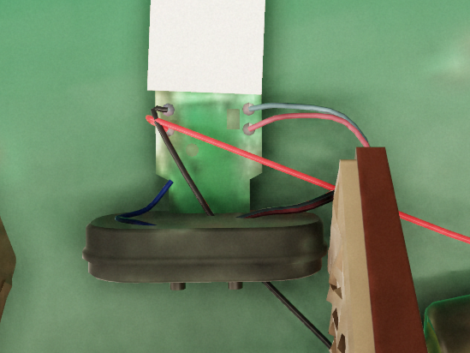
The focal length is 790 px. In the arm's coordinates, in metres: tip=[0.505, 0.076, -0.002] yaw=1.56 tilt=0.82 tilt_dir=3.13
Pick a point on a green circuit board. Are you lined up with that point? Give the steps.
Green circuit board: pixel (202, 128)
Spot straight below the gripper: (179, 200)
Error right in the picture ≈ 0.003 m
Error up in the picture ≈ 0.011 m
Picture right, in the arm's axes = (cos(yaw), sin(yaw)) = (cos(1.56), sin(1.56)) = (0.011, 1.000)
Picture up, in the arm's axes = (-sin(yaw), cos(yaw)) = (-1.000, 0.011)
Move = error right × picture right + error up × picture up = 0.003 × (0.011, 1.000) + 0.011 × (-1.000, 0.011) = (-0.011, 0.003) m
Goal = tip + move = (0.505, 0.076) + (-0.011, 0.003) = (0.494, 0.079) m
Length of the move = √((-0.011)² + 0.003²) = 0.011 m
Lined up (within 0.02 m)? 0.011 < 0.02, so yes
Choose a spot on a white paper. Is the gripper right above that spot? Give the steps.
White paper: pixel (211, 37)
Spot straight below the gripper: (179, 200)
Error right in the picture ≈ 0.005 m
Error up in the picture ≈ 0.024 m
Picture right, in the arm's axes = (cos(yaw), sin(yaw)) = (cos(1.56), sin(1.56)) = (0.011, 1.000)
Picture up, in the arm's axes = (-sin(yaw), cos(yaw)) = (-1.000, 0.011)
Move = error right × picture right + error up × picture up = 0.005 × (0.011, 1.000) + 0.024 × (-1.000, 0.011) = (-0.024, 0.005) m
Goal = tip + move = (0.505, 0.076) + (-0.024, 0.005) = (0.481, 0.081) m
Length of the move = √((-0.024)² + 0.005²) = 0.025 m
Lined up (within 0.02 m)? 0.025 ≥ 0.02, so no
